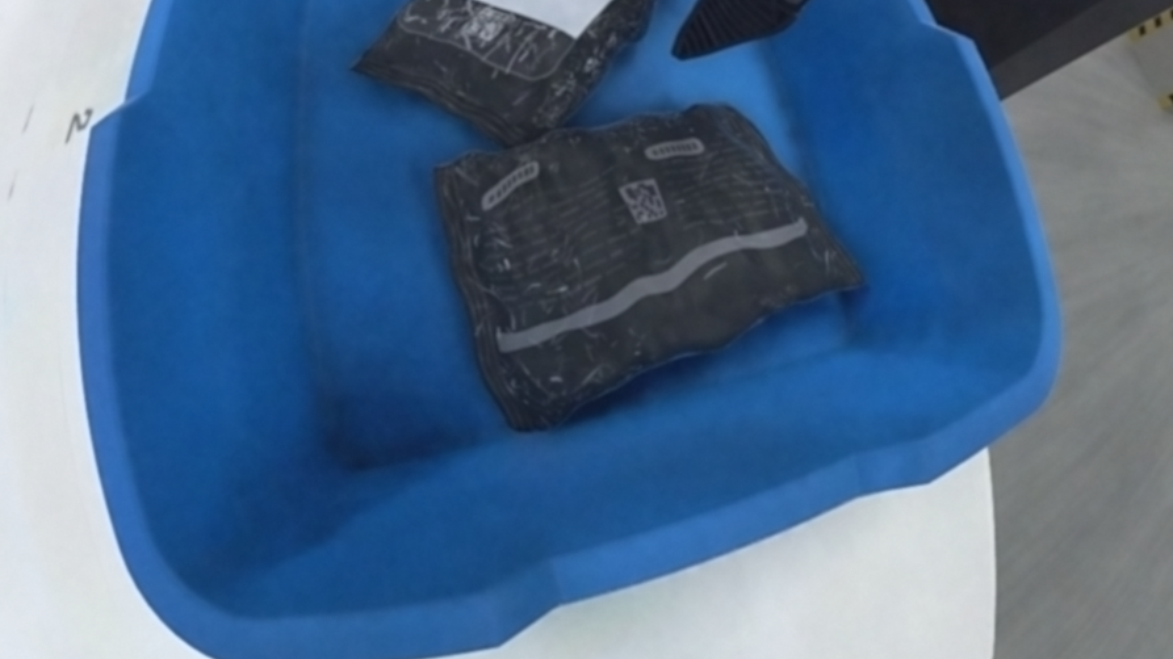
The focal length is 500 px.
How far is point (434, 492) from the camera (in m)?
0.11
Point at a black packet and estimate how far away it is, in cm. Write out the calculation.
Position in the image: (616, 259)
Edge pixels: (579, 127), (685, 355)
Size in the image = √((685 - 579)² + (355 - 127)²) = 251 px
Actual size ≈ 7.3 cm
Distance from the camera = focal length · actual size / size in the image = 500 · 7.3 / 251 = 14.5 cm
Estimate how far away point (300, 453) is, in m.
0.12
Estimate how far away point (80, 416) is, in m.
0.10
